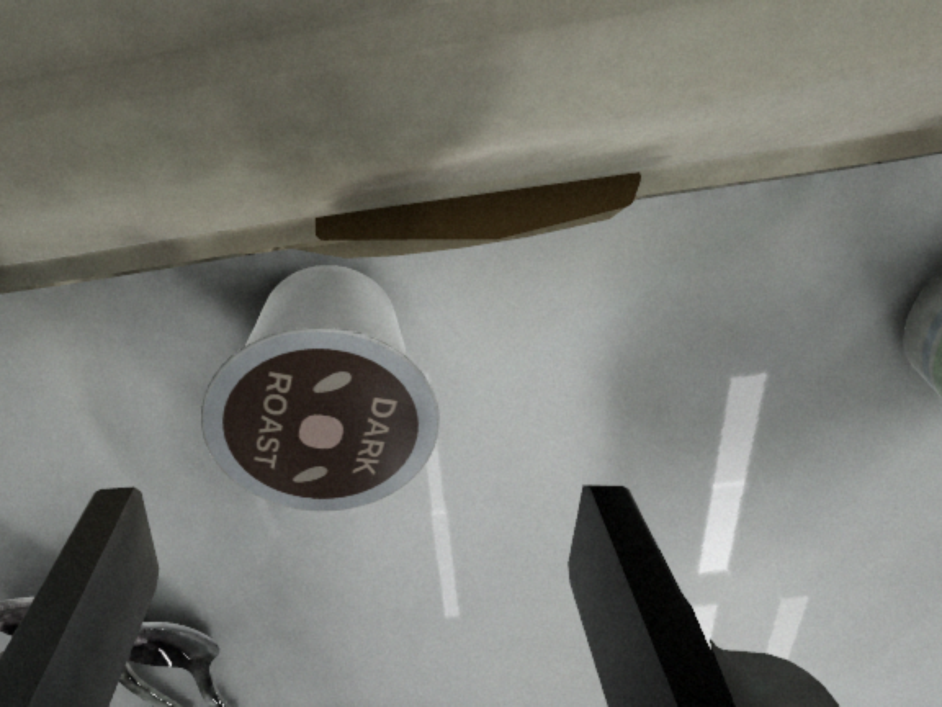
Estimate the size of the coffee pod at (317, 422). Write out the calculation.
Actual span ≈ 5.4 cm
Endpoints: (265, 499), (394, 311)
Span in the image = √((394 - 265)² + (499 - 311)²) = 228 px
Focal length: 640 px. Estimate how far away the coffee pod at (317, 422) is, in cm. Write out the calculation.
Depth = focal length × actual span / span in the image = 640 × 5.4 / 228 = 15.2 cm
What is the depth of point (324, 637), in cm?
25.7
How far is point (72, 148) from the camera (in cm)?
7.4
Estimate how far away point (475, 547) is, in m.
0.229
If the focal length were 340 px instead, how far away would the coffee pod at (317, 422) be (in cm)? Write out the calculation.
Depth = focal length × actual span / span in the image = 340 × 5.4 / 228 = 8.1 cm
